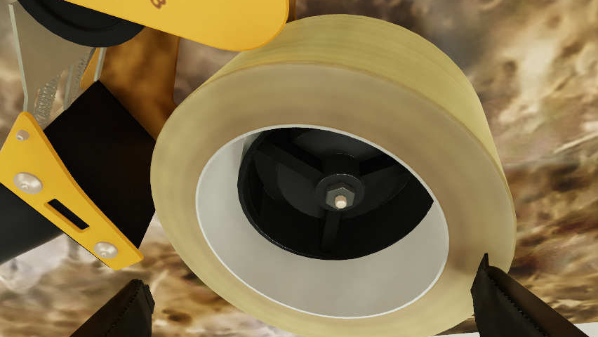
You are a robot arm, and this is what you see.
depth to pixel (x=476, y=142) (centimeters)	8.6
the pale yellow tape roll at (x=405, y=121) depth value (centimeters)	8.7
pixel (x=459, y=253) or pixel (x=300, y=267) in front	pixel (x=459, y=253)
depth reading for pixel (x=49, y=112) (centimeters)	12.9
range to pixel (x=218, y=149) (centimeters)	10.6
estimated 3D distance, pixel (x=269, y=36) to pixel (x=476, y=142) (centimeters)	5.4
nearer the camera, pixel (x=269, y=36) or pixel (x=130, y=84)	pixel (x=269, y=36)
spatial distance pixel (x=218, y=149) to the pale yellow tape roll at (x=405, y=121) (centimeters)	5.1
